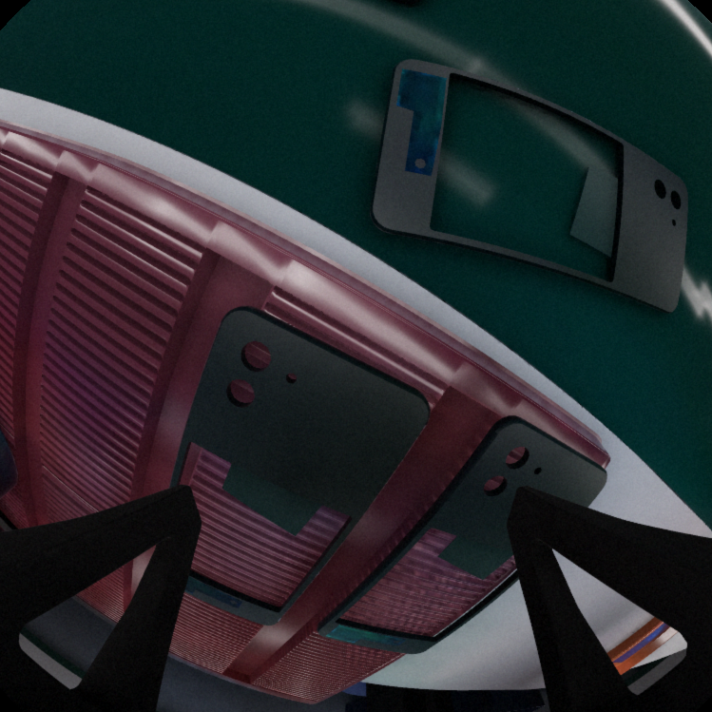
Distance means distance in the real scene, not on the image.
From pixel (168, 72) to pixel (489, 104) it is 13.9 cm.
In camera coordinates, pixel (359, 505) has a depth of 11.5 cm.
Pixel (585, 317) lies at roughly 12.3 cm from the camera.
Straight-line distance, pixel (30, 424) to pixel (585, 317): 29.5 cm.
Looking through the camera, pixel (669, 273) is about 11.0 cm away.
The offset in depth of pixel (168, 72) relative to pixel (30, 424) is -3.2 cm.
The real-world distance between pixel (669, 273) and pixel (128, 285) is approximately 23.7 cm.
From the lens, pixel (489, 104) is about 10.1 cm away.
